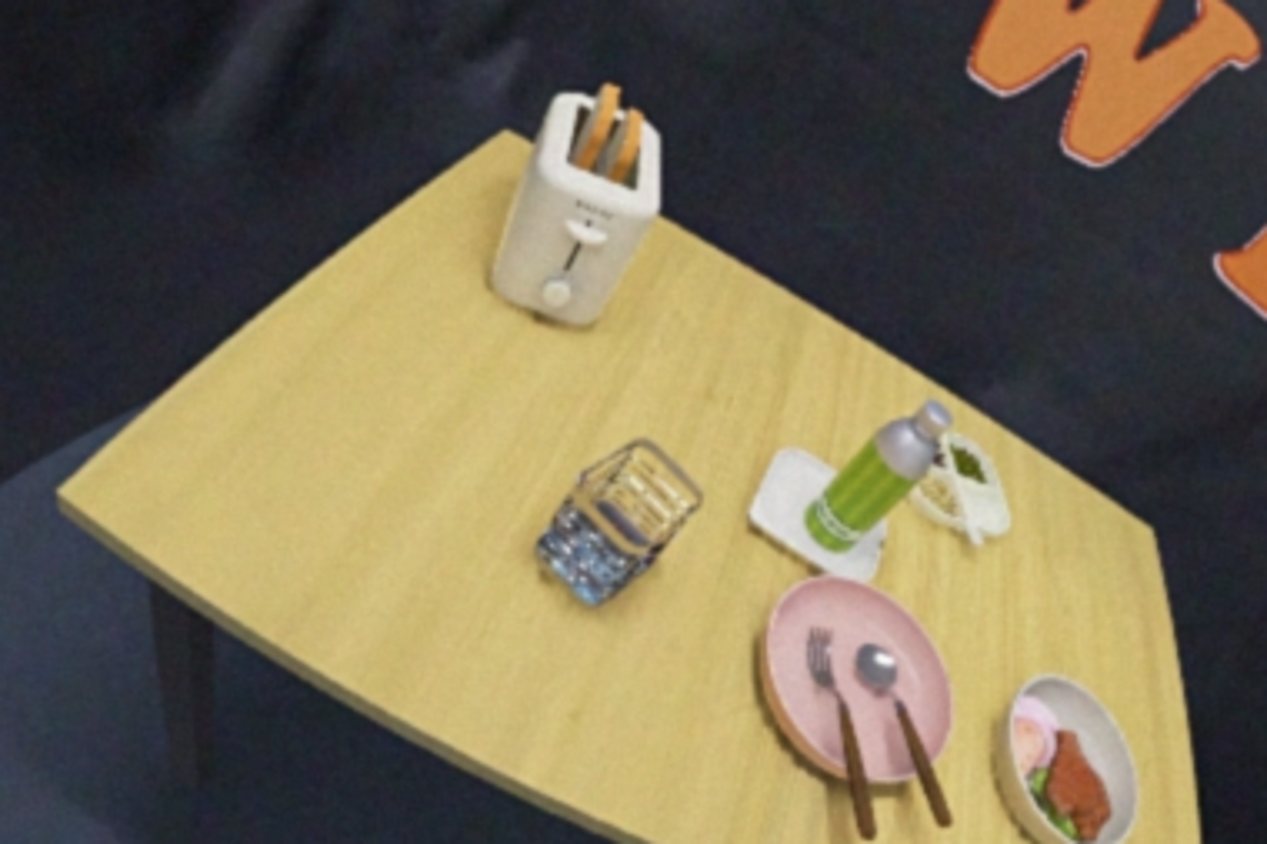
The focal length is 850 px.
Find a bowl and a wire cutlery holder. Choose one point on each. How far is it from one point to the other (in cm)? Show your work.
Bowl: pixel (1068, 702), depth ≈ 77.1 cm
Wire cutlery holder: pixel (548, 552), depth ≈ 66.1 cm
Gap across the image ≈ 56.9 cm
Depth gap = 77.1 - 66.1 = 11.0 cm
Total distance = sqrt(gap across the image^2 + depth gap^2) = sqrt(56.9^2 + 11.0^2) = 58.0 cm
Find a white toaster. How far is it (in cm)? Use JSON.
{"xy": [565, 251], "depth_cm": 81.0}
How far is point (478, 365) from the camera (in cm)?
78.3
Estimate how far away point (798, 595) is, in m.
0.726
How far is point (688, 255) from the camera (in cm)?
108.0
